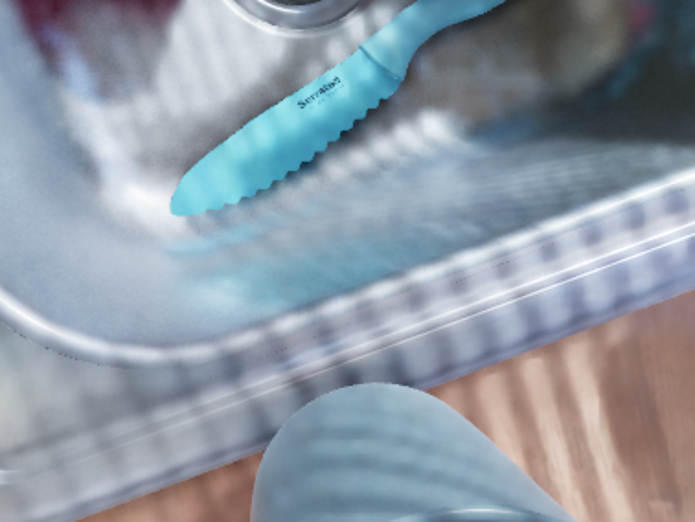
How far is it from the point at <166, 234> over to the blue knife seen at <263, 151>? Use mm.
I get 77 millimeters.
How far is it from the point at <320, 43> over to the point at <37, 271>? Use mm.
I get 239 millimeters.
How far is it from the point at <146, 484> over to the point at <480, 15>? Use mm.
I get 345 millimeters.
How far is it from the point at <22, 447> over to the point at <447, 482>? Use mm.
I get 162 millimeters.
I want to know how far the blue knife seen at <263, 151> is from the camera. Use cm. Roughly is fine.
Roughly 41 centimeters from the viewpoint.
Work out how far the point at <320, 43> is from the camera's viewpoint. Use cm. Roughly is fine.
It's 42 centimeters away.
